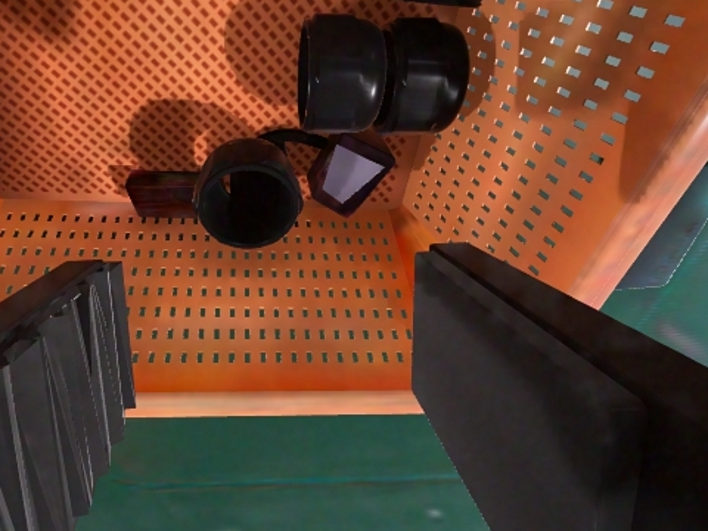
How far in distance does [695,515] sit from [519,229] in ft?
0.447

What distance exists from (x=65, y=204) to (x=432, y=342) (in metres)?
0.184

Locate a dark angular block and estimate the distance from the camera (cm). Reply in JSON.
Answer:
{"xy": [331, 179], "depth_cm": 18.3}

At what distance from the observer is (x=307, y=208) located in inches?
8.51

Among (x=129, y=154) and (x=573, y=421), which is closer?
(x=573, y=421)

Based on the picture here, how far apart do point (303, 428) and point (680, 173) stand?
0.980 feet

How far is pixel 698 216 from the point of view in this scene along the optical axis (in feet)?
0.871

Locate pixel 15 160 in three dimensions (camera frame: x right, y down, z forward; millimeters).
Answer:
(-146, -45, 167)

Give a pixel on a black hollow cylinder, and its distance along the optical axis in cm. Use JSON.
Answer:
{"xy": [283, 198], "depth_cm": 18.2}

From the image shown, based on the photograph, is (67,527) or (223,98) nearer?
(67,527)

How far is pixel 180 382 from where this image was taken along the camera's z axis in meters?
0.154

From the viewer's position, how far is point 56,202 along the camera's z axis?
183mm

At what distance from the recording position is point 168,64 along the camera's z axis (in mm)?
159

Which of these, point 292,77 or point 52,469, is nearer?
point 52,469

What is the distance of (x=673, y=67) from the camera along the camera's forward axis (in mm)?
118

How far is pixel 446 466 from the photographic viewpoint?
436mm

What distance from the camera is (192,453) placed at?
0.353 m

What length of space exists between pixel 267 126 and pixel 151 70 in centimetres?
5.2

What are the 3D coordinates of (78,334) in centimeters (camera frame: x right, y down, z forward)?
(-3.7, 0.9, 5.6)
